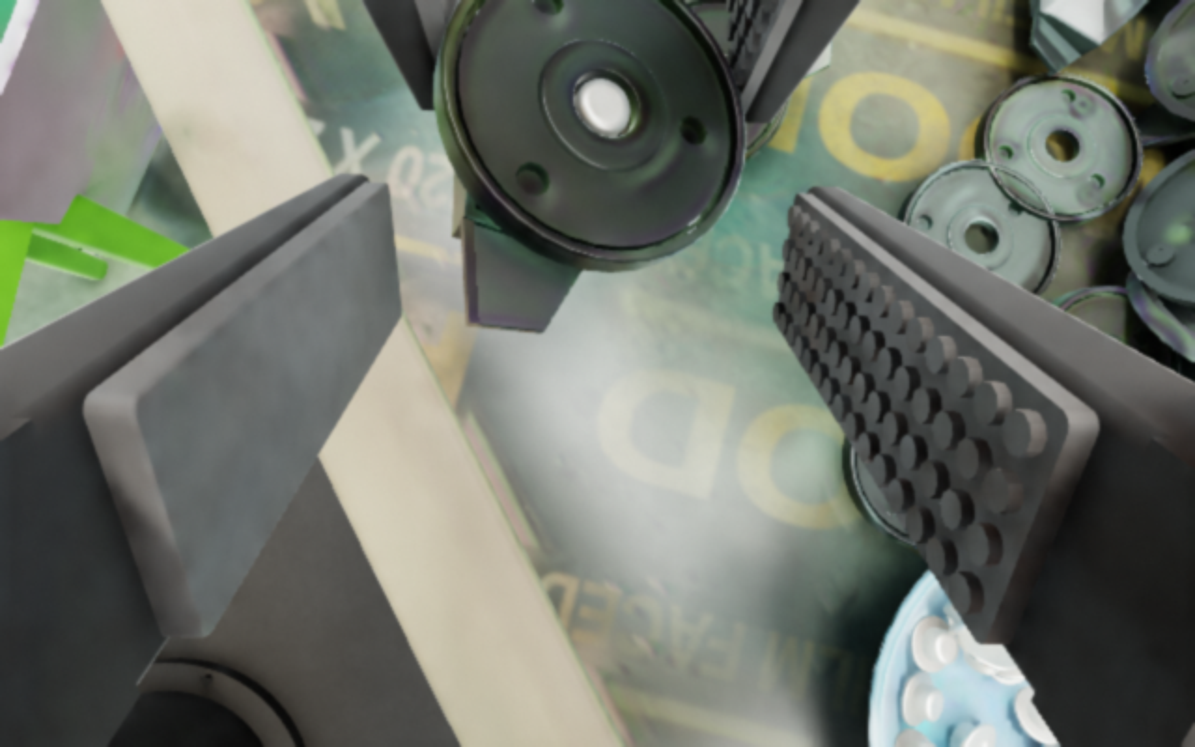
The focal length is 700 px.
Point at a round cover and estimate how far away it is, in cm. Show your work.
Position in the image: (1012, 146)
Edges: (1013, 84), (1109, 210)
Span in the image = √((1109 - 1013)² + (210 - 84)²) = 158 px
Physical span ≈ 4.4 cm
Distance from the camera = focal length · physical span / span in the image = 700 · 4.4 / 158 = 19.5 cm
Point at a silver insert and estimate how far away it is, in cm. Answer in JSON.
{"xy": [912, 704], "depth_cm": 16.2}
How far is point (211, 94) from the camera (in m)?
0.185
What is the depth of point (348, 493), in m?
0.172
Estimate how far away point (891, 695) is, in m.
0.162
